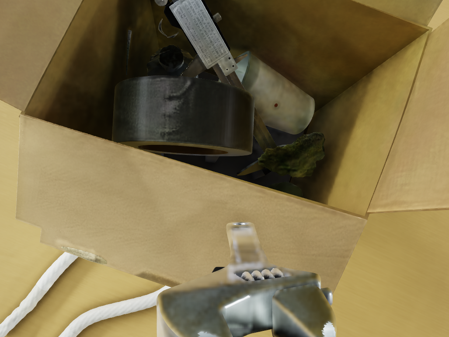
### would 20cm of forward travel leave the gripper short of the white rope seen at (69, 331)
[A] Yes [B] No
B

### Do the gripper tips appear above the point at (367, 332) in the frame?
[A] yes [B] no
A

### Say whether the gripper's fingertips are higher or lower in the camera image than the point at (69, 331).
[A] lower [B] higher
B

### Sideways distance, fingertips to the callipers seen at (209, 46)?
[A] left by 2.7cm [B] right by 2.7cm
A

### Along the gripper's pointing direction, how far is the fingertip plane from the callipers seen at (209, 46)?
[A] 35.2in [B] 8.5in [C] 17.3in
B

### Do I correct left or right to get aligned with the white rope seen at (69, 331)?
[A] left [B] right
A

